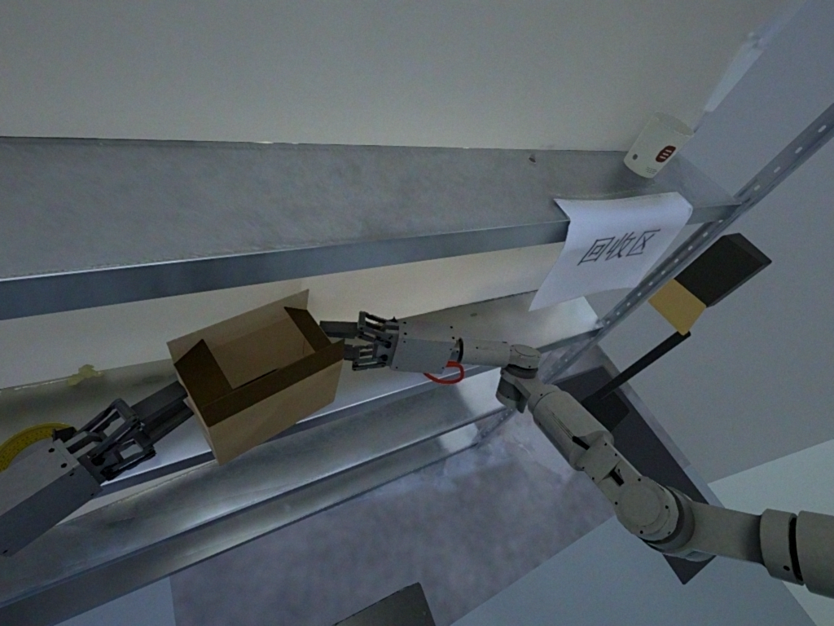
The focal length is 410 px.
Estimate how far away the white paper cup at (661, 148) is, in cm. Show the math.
Physical size ≈ 6.2 cm
Edges: (640, 135), (673, 156)
Apparent size = √((673 - 640)² + (156 - 135)²) = 39 px
Distance = focal length · physical size / apparent size = 410 · 6.2 / 39 = 65.2 cm
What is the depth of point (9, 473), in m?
0.402
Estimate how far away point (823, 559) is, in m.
0.369
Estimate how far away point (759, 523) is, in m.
0.433
